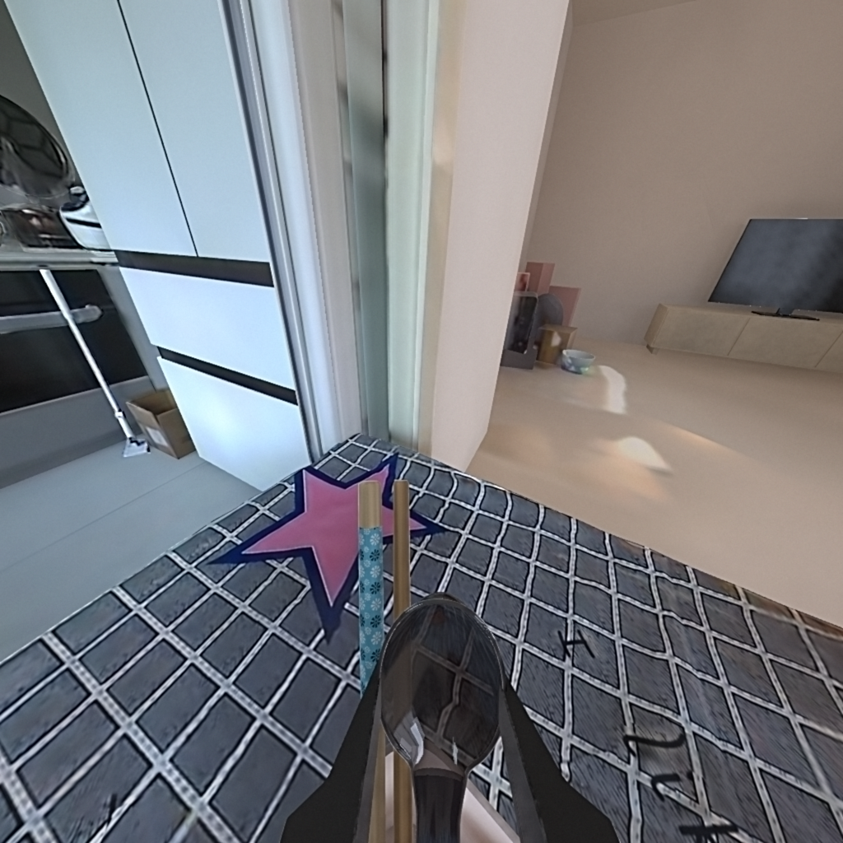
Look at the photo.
With a tolerance of 0.4 inches, is the gripper pointed at the plain wooden chopstick near (402, 533)?
=> no
pointing line of jaws within 2 inches of the blue patterned chopstick near (372, 597)
=> yes
